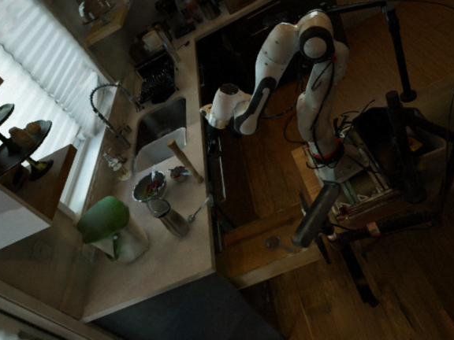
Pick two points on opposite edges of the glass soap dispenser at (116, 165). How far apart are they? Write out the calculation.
Physical size ≈ 19.8 cm
Edges: (106, 152), (126, 179)
Size in the image = √((126 - 106)² + (179 - 152)²) = 34 px
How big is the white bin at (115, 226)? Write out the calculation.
Physical size ≈ 30.9 cm
Edges: (92, 206), (133, 261)
Size in the image = √((133 - 92)² + (261 - 206)²) = 69 px
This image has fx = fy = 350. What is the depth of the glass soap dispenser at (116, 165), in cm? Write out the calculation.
Distance from the camera = focal length × physical size / size in the image = 350 × 19.8 / 34 = 203.8 cm
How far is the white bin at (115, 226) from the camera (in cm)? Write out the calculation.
Distance from the camera = focal length × physical size / size in the image = 350 × 30.9 / 69 = 156.7 cm
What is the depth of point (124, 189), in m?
2.017
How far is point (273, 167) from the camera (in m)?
2.971
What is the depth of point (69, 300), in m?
1.467
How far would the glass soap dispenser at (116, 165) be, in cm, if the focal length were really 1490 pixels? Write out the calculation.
Distance from the camera = focal length × physical size / size in the image = 1490 × 19.8 / 34 = 867.7 cm
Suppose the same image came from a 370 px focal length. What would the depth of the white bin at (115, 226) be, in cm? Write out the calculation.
Distance from the camera = focal length × physical size / size in the image = 370 × 30.9 / 69 = 165.7 cm
